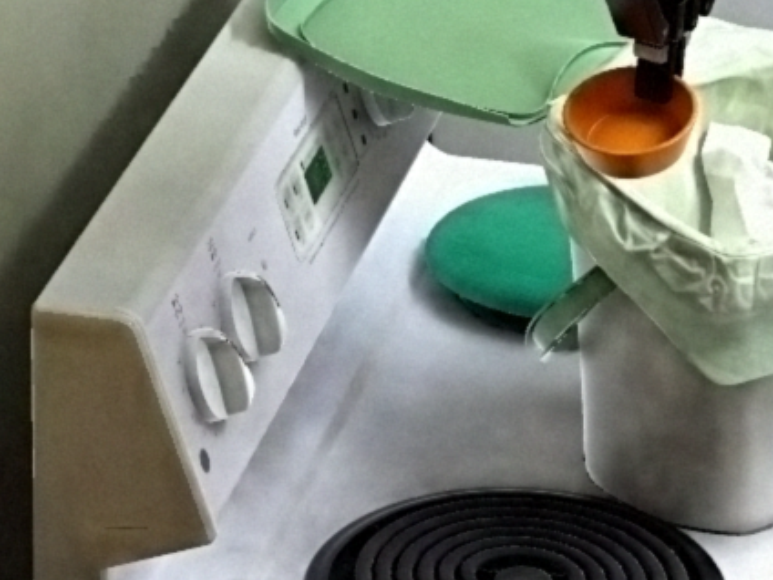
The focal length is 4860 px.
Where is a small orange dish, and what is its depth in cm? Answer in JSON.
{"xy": [606, 135], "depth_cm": 276.3}
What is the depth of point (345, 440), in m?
3.009
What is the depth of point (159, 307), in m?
2.647
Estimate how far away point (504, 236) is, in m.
3.211
